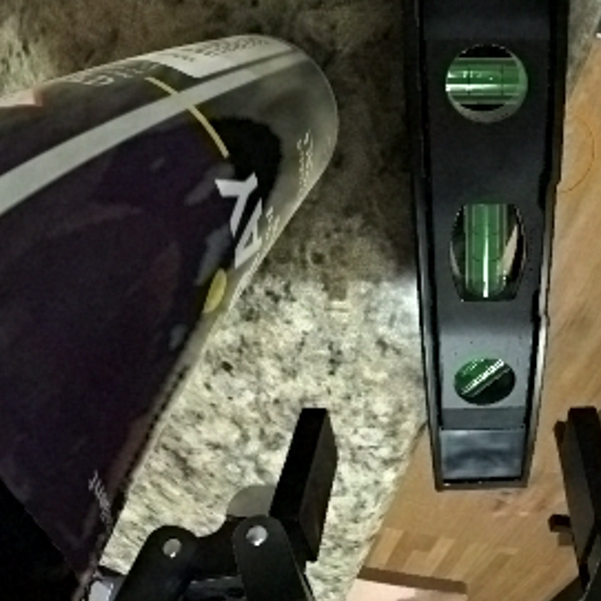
(1) Quick sanity check: the surface at (220, 256) more than 120 mm out from the camera? Return a boolean.
Solution: False
(2) How far away does the surface at (442, 205) sit from the point where this was shot (mm)? Leave out the unit.
Solution: 127
(3) What is the distance between the camera and the surface at (371, 331) (mm)? Leave out the unit.
Solution: 172
(4) What's the distance from my viewpoint to the surface at (267, 298) (mm)? Leave out the unit.
Solution: 176
